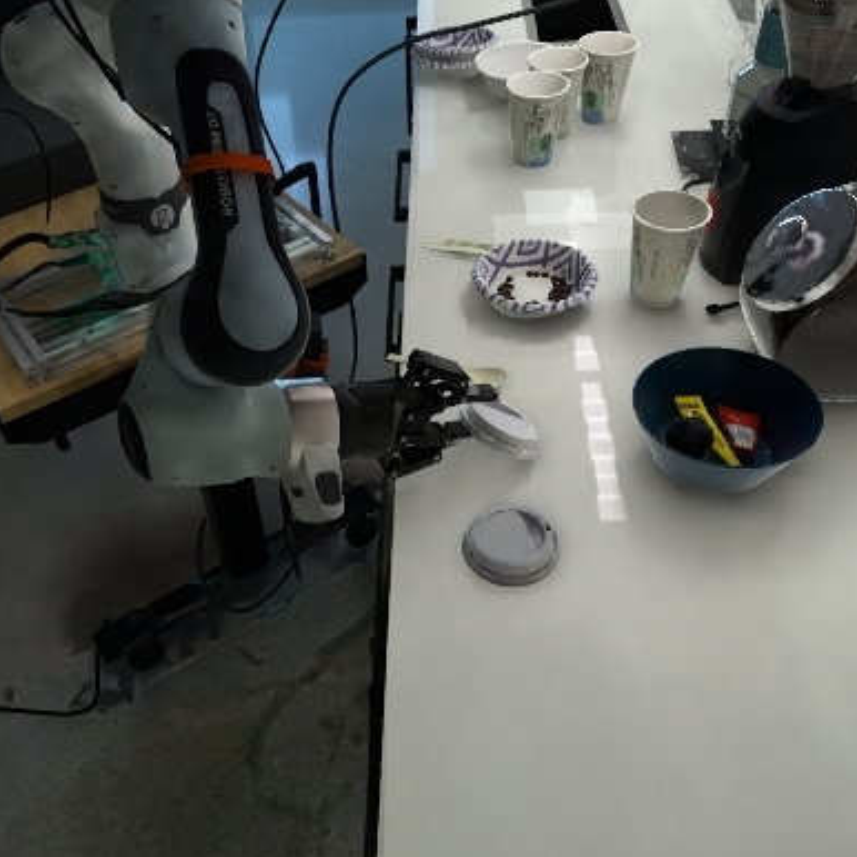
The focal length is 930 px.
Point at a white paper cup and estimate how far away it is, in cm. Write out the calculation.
Pixel: (667, 225)
Edges: (669, 305), (672, 188)
Apparent size = sqrt((672 - 669)**2 + (305 - 188)**2) = 117 px
True size ~ 13.5 cm
Depth = focal length * true size / apparent size = 930 * 13.5 / 117 = 107.3 cm
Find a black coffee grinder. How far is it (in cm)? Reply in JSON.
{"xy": [807, 132], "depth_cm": 98.7}
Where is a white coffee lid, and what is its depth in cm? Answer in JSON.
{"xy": [511, 434], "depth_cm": 91.1}
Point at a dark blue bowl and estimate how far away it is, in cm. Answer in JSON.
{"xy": [676, 376], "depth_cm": 95.9}
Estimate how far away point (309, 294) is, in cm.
148.5
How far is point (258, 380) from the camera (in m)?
0.701
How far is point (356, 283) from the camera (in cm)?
152.9
